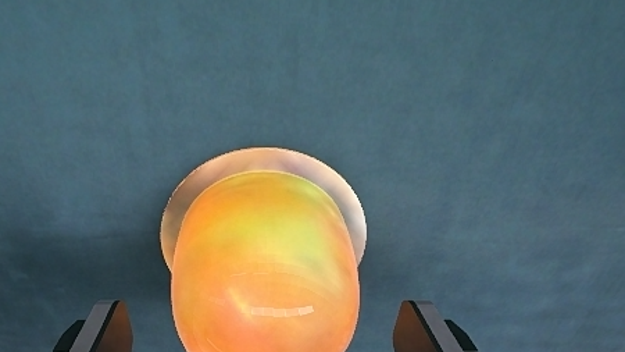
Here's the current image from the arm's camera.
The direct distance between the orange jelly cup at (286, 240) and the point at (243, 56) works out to 6 centimetres.
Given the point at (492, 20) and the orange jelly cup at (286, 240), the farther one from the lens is the point at (492, 20).
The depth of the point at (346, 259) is 11 centimetres.
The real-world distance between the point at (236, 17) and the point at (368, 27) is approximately 4 centimetres.
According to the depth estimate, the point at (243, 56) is 11 centimetres from the camera.
